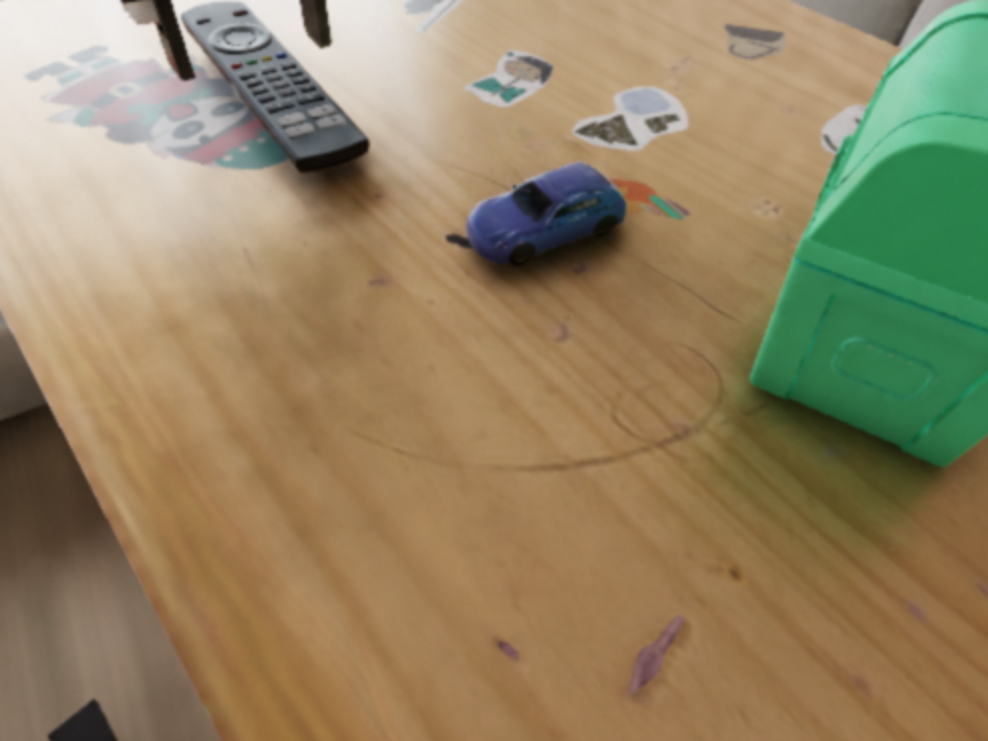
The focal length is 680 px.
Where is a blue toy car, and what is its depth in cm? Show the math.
Position in the image: (524, 218)
Opposite edges: (469, 241), (617, 188)
Apparent span = √((617 − 469)² + (241 − 188)²) = 157 px
Real span ≈ 6.6 cm
Depth = focal length × real span ÷ apparent span = 680 × 6.6 ÷ 157 = 28.6 cm
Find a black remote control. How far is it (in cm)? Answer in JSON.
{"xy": [333, 141], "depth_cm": 31.1}
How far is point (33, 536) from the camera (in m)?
1.179
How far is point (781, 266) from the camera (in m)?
0.292
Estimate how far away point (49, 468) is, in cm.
126.6
